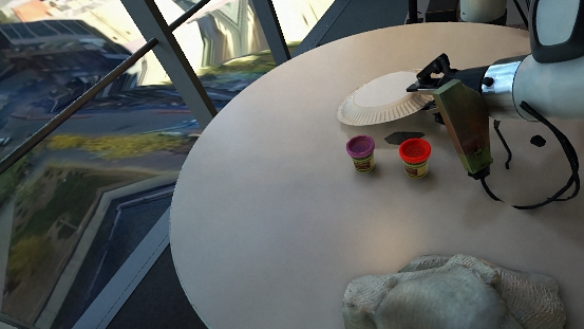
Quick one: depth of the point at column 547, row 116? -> 42.2 cm, roughly.
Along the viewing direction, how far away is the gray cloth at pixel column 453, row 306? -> 36.3 cm.
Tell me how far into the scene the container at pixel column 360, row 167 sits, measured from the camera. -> That's 62.6 cm.
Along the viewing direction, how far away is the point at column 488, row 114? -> The camera is 49.3 cm from the point at column 488, row 114.
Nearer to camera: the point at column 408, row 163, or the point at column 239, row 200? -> That's the point at column 408, row 163.
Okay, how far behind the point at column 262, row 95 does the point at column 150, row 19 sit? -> Estimated 93.0 cm.
